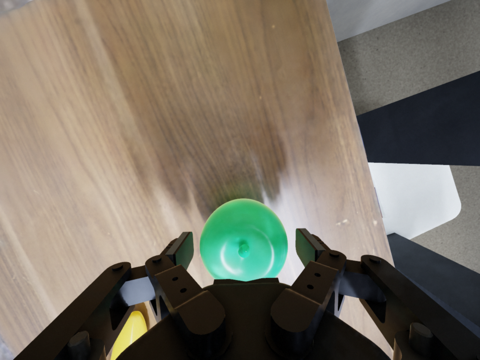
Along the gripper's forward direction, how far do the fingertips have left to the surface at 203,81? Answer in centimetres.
about 3.9 cm
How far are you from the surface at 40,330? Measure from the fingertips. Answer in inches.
about 11.1 in
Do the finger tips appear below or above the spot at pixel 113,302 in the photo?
above
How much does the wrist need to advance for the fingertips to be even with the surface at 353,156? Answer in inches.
about 1.5 in
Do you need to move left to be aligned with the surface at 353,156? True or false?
false
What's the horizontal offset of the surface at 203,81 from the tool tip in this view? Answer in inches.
left: 1.6 in
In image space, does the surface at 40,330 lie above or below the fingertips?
below
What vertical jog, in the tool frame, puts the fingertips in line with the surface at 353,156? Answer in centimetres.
up: 7.0 cm
